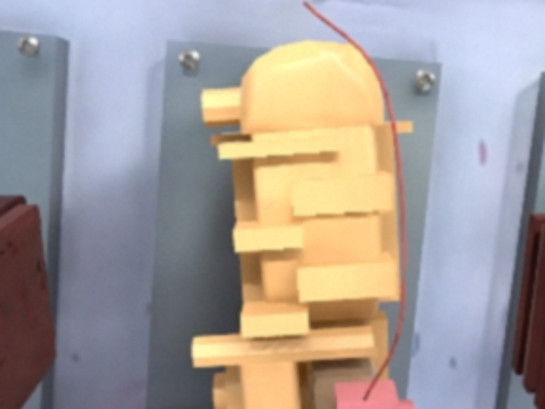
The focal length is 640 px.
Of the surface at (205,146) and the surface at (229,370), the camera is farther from the surface at (205,146).
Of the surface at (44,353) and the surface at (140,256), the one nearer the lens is the surface at (44,353).
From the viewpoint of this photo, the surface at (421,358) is eighteen centimetres away.
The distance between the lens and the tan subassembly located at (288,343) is nine centimetres.
